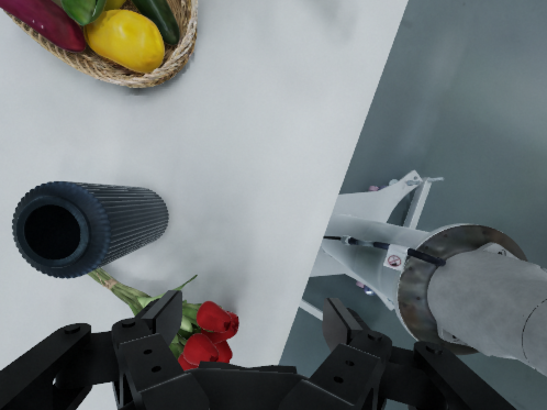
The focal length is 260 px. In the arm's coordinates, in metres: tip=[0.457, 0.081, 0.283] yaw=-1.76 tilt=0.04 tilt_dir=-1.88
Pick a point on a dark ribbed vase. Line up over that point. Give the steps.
Dark ribbed vase: pixel (114, 214)
Going straight down, the gripper lands at: (249, 234)
Gap right in the image ≈ -0.138 m
Gap up in the image ≈ 0.041 m
Image right, in the arm's axes = (cos(yaw), sin(yaw)) = (cos(-1.76), sin(-1.76)) = (-0.188, -0.982)
Image up, in the arm's axes = (-sin(yaw), cos(yaw)) = (0.982, -0.188)
Move = gap right * image right + gap up * image up = -0.138 * (-0.188, -0.982) + 0.041 * (0.982, -0.188) = (0.066, 0.128) m
Target = tip + move = (0.457, 0.081) + (0.066, 0.128) = (0.523, 0.209) m
Distance to move = sqrt(0.066^2 + 0.128^2) = 0.144 m
Already lined up (within 0.02 m)? 0.144 >= 0.02, so no
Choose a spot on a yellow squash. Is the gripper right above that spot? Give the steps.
Yellow squash: pixel (133, 42)
Going straight down, the gripper lands at: (249, 234)
Gap right in the image ≈ -0.159 m
Gap up in the image ≈ 0.258 m
Image right, in the arm's axes = (cos(yaw), sin(yaw)) = (cos(-1.76), sin(-1.76)) = (-0.188, -0.982)
Image up, in the arm's axes = (-sin(yaw), cos(yaw)) = (0.982, -0.188)
Move = gap right * image right + gap up * image up = -0.159 * (-0.188, -0.982) + 0.258 * (0.982, -0.188) = (0.283, 0.108) m
Target = tip + move = (0.457, 0.081) + (0.283, 0.108) = (0.740, 0.189) m
Distance to move = sqrt(0.283^2 + 0.108^2) = 0.303 m
Lined up (within 0.02 m)? 0.303 >= 0.02, so no
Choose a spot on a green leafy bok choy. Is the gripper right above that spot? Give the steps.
Green leafy bok choy: pixel (78, 4)
Going straight down, the gripper lands at: (249, 234)
Gap right in the image ≈ -0.216 m
Gap up in the image ≈ 0.287 m
Image right, in the arm's axes = (cos(yaw), sin(yaw)) = (cos(-1.76), sin(-1.76)) = (-0.188, -0.982)
Image up, in the arm's axes = (-sin(yaw), cos(yaw)) = (0.982, -0.188)
Move = gap right * image right + gap up * image up = -0.216 * (-0.188, -0.982) + 0.287 * (0.982, -0.188) = (0.322, 0.158) m
Target = tip + move = (0.457, 0.081) + (0.322, 0.158) = (0.779, 0.239) m
Distance to move = sqrt(0.322^2 + 0.158^2) = 0.359 m
Lined up (within 0.02 m)? 0.359 >= 0.02, so no
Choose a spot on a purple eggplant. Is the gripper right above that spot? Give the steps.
Purple eggplant: pixel (47, 25)
Going straight down, the gripper lands at: (249, 234)
Gap right in the image ≈ -0.270 m
Gap up in the image ≈ 0.274 m
Image right, in the arm's axes = (cos(yaw), sin(yaw)) = (cos(-1.76), sin(-1.76)) = (-0.188, -0.982)
Image up, in the arm's axes = (-sin(yaw), cos(yaw)) = (0.982, -0.188)
Move = gap right * image right + gap up * image up = -0.270 * (-0.188, -0.982) + 0.274 * (0.982, -0.188) = (0.320, 0.214) m
Target = tip + move = (0.457, 0.081) + (0.320, 0.214) = (0.777, 0.295) m
Distance to move = sqrt(0.320^2 + 0.214^2) = 0.385 m
Lined up (within 0.02 m)? 0.385 >= 0.02, so no
